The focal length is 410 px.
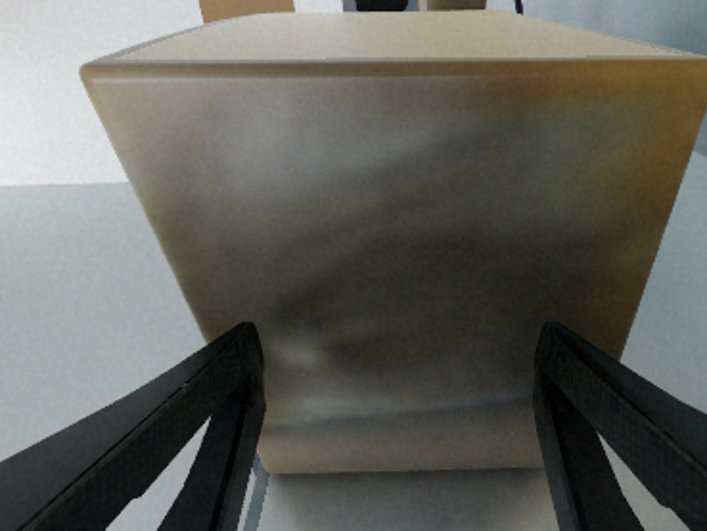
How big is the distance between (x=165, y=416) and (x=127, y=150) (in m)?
0.056

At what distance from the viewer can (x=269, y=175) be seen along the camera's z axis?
0.292ft

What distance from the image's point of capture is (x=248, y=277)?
10.4cm

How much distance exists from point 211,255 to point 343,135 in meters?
0.044

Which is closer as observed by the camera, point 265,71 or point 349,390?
point 265,71

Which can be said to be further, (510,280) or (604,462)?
(510,280)

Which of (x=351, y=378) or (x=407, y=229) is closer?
(x=407, y=229)

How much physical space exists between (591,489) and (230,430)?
0.245 ft

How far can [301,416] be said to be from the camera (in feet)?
0.439

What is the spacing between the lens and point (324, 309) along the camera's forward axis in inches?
4.25

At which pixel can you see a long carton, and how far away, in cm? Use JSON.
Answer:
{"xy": [338, 154], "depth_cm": 8.5}

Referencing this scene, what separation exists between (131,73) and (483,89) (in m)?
0.066

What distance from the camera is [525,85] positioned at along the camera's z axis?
0.249ft

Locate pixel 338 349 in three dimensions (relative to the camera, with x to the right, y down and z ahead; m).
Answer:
(-0.004, 0.024, 0.116)

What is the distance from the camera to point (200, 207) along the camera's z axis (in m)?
0.094

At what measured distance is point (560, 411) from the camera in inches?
3.32

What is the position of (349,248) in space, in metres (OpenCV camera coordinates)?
(0.000, -0.004, 0.097)

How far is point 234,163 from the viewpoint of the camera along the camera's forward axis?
88 mm
